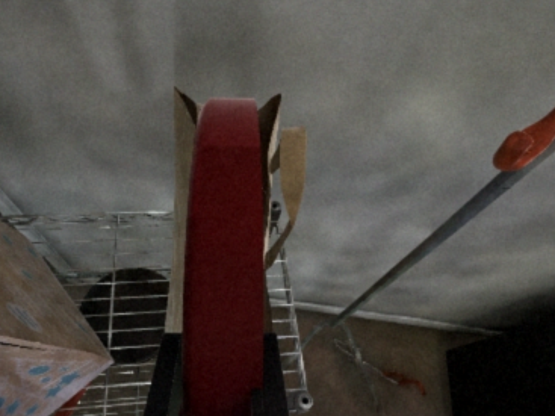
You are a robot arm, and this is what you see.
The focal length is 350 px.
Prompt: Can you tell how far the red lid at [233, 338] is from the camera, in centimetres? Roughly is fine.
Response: approximately 7 cm

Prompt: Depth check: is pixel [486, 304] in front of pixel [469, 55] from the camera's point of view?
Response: no

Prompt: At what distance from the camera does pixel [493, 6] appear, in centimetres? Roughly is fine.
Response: approximately 56 cm

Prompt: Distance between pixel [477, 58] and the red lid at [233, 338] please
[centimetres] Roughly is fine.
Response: approximately 68 cm

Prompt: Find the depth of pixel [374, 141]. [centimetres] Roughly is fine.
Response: approximately 77 cm

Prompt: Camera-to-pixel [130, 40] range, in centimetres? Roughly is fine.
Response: approximately 59 cm

